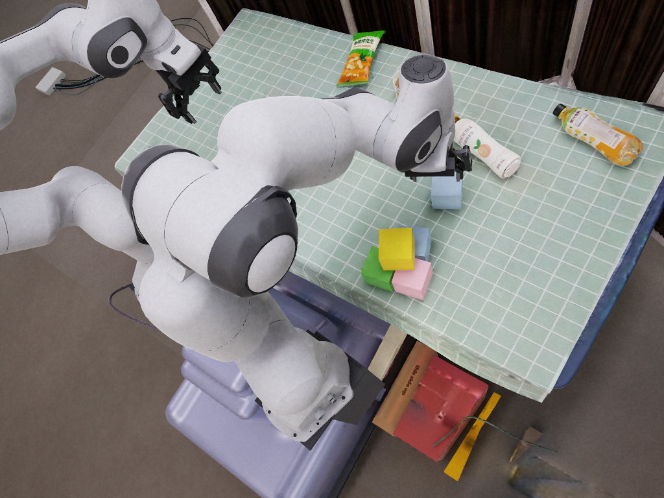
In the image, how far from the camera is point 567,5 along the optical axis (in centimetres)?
151.5

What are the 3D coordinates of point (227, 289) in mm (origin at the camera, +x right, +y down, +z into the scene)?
(-103, 40, 467)

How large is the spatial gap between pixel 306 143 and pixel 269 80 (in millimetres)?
1067

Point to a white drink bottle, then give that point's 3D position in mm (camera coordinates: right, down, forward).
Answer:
(486,148), at (369, -240, 1134)

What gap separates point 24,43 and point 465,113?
0.985m

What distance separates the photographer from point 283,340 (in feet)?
2.406

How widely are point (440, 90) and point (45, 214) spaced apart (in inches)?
28.67

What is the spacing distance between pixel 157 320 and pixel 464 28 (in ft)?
4.624

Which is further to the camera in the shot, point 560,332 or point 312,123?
point 560,332

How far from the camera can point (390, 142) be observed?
2.443 ft

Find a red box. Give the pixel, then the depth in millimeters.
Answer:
[431,408], 1331 millimeters

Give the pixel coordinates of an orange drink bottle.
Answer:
[618, 142]

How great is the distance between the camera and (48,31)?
84.0cm

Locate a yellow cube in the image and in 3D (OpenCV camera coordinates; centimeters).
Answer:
(399, 249), at (14.2, 0.1, 100.1)

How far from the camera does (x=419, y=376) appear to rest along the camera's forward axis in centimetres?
139.1

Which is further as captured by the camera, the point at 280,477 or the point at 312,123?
the point at 280,477

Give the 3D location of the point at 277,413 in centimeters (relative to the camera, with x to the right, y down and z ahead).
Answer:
(-8.2, 24.9, 71.7)

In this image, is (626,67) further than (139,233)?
Yes

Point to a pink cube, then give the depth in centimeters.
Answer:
(419, 288), 103.0 centimeters

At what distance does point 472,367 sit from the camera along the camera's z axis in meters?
1.064

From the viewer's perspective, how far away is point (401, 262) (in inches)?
39.81

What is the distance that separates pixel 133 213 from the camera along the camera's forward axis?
519mm
